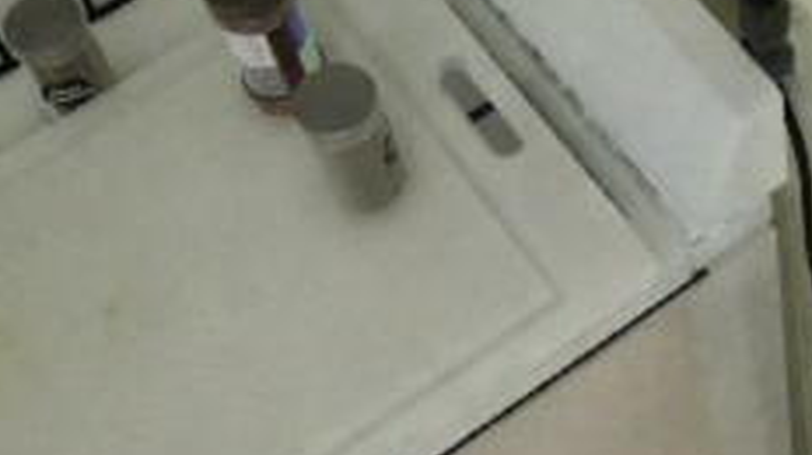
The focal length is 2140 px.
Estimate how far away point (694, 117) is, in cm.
115.1
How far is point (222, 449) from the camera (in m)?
1.100
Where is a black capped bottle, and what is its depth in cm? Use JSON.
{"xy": [257, 50], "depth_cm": 115.2}
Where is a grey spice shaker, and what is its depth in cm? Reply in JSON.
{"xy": [78, 89], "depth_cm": 121.7}
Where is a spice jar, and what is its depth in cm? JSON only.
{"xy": [327, 117], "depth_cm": 109.9}
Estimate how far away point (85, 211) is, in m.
1.182
